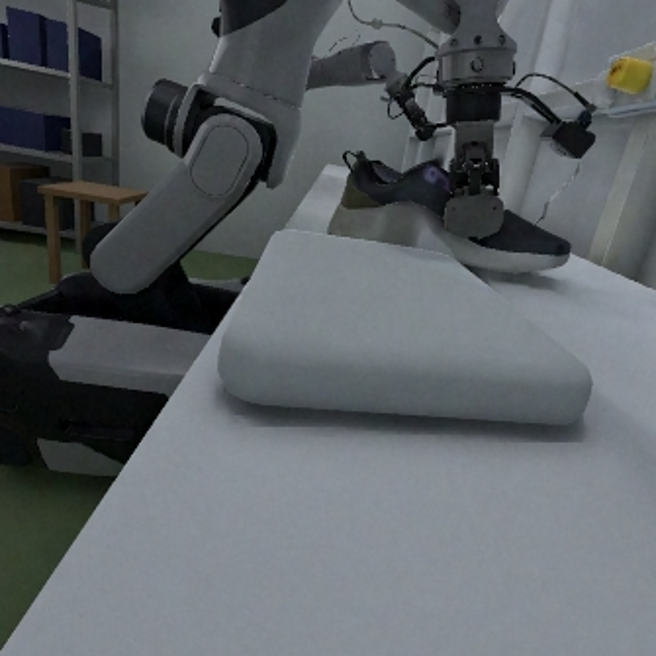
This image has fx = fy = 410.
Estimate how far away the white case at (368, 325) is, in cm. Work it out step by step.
Physical size ≈ 15.2 cm
Opposite edges: (233, 313), (559, 342)
Size in pixels = √((559 − 233)² + (342 − 313)²) = 327 px
Distance from the camera = focal length × physical size ÷ size in pixels = 410 × 15.2 ÷ 327 = 19.1 cm
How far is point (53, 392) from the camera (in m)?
0.818
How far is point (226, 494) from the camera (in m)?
0.116
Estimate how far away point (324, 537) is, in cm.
10.9
